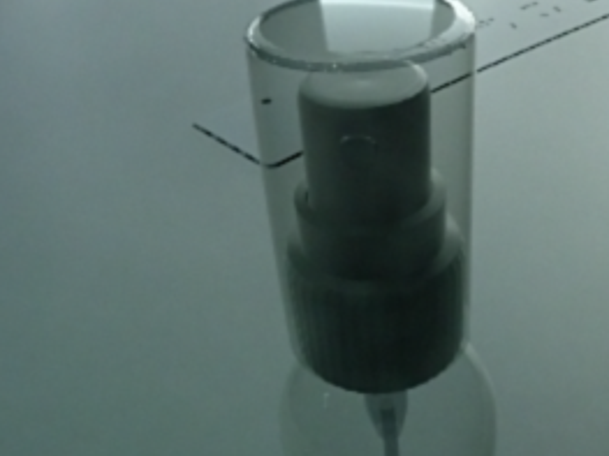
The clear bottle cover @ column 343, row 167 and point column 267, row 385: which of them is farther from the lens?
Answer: I think point column 267, row 385.
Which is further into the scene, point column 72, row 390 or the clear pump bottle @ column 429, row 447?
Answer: Point column 72, row 390 is the more distant one.
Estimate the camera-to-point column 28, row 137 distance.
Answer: Depth: 34 cm.
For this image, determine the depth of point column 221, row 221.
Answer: It's 26 cm away.
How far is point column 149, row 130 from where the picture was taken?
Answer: Point column 149, row 130 sits about 33 cm away.
